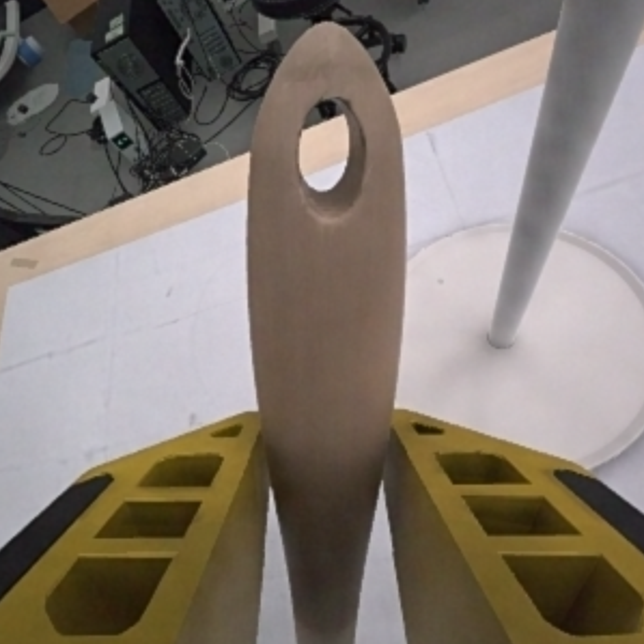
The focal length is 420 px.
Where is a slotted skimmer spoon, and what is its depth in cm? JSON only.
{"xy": [324, 276], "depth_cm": 5.5}
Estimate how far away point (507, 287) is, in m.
0.23
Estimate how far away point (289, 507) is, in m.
0.08
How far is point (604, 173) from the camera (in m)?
0.36
